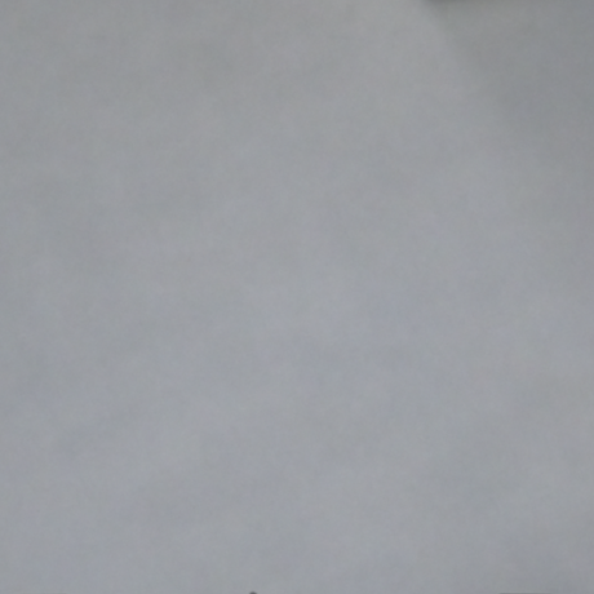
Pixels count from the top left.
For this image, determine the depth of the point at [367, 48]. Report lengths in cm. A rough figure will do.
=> ~24 cm
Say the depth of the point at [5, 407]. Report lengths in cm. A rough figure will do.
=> ~25 cm
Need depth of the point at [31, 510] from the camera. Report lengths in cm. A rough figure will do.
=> ~25 cm
